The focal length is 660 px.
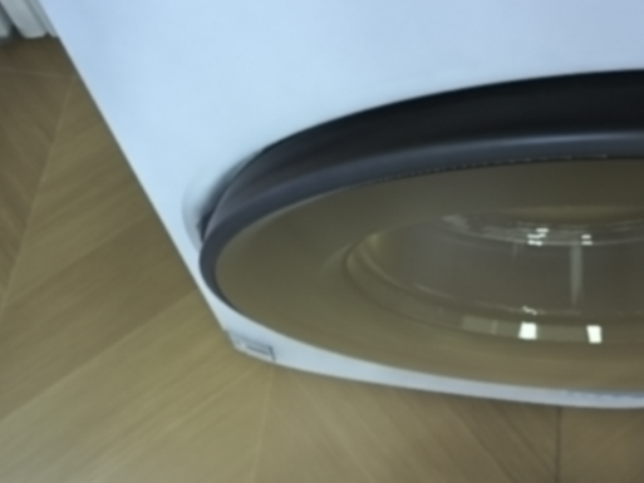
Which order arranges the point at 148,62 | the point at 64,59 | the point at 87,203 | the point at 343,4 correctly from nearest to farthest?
the point at 343,4
the point at 148,62
the point at 87,203
the point at 64,59

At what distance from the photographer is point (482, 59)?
8.89 inches

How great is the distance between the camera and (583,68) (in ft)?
0.73

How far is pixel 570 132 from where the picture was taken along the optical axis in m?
0.23

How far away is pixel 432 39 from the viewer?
0.22m

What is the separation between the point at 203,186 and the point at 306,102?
0.12 m

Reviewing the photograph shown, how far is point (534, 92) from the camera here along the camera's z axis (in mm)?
246

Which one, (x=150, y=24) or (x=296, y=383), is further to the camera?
(x=296, y=383)

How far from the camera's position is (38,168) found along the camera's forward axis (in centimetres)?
100.5

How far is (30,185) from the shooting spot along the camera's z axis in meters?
0.99

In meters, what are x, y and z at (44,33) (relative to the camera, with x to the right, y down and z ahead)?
(-0.432, -0.324, 1.052)

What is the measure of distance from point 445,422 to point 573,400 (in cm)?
16.6

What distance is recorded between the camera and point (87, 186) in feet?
3.27

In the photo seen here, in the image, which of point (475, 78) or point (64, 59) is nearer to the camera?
point (475, 78)

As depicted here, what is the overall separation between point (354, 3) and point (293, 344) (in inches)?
21.33

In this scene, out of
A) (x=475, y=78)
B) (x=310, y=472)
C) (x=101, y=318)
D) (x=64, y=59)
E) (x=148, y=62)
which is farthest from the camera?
(x=64, y=59)

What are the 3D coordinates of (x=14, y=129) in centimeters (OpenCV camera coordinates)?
(-47.0, -17.0, 102.8)

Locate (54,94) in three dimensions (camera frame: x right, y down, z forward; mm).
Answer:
(-417, -229, 1051)

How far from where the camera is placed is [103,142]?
1021mm

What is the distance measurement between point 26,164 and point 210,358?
413 mm

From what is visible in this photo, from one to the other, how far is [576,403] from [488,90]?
0.68 meters

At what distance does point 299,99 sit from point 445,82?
2.38 inches

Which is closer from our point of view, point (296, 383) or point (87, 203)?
point (296, 383)
